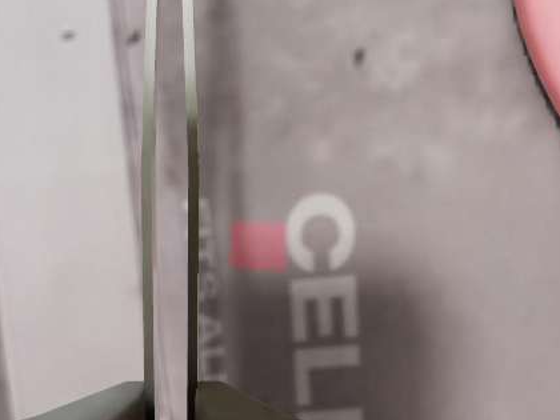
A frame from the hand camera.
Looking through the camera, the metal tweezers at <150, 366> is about 11.8 centimetres away.
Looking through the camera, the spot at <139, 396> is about 11.0 centimetres away.
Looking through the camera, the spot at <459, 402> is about 18.1 centimetres away.
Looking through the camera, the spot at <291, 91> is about 17.2 centimetres away.
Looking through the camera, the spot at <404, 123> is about 17.4 centimetres away.
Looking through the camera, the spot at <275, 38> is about 17.1 centimetres away.
